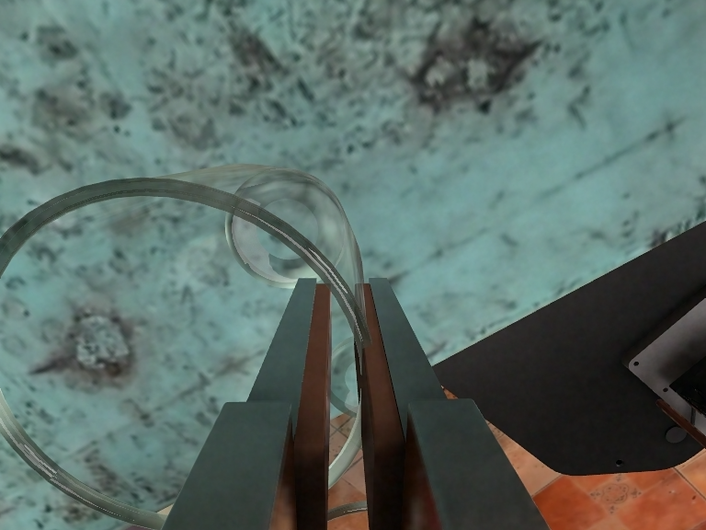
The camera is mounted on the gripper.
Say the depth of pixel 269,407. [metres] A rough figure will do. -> 0.04 m from the camera.
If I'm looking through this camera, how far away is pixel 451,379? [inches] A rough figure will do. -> It's 21 in away.
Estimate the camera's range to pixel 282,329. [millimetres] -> Looks like 61 mm.
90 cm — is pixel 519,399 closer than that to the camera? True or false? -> true
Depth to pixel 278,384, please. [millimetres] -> The depth is 48 mm.
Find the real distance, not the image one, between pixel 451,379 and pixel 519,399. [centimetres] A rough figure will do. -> roughly 10 cm
